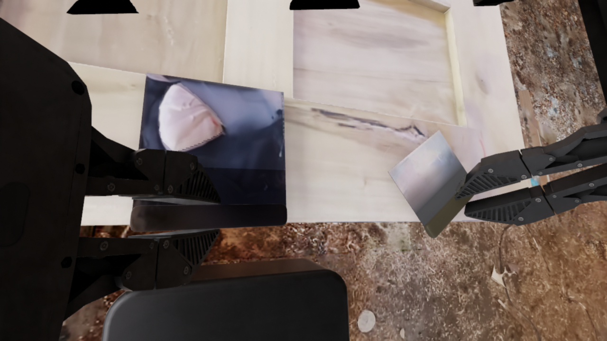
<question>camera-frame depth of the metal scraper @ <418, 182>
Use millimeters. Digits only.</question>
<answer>298</answer>
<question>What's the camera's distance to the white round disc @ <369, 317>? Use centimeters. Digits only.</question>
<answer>102.0</answer>
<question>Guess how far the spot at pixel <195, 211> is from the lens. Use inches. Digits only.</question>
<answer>7.8</answer>
